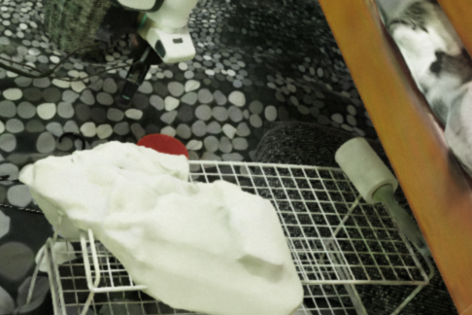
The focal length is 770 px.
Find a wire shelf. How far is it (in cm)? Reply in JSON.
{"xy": [423, 283], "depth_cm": 119.5}
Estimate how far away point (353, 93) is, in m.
2.087
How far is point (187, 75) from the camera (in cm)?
191.4
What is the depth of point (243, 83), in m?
1.934
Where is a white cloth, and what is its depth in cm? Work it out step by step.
Location: (203, 225)
Opposite edges: (43, 159), (303, 298)
Span in pixels = √((303 - 43)² + (298 - 159)²) = 295 px
Real span ≈ 42.3 cm
Distance from the camera = focal length × real span / span in pixels = 770 × 42.3 / 295 = 110.4 cm
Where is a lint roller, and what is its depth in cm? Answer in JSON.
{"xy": [363, 176], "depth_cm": 128.0}
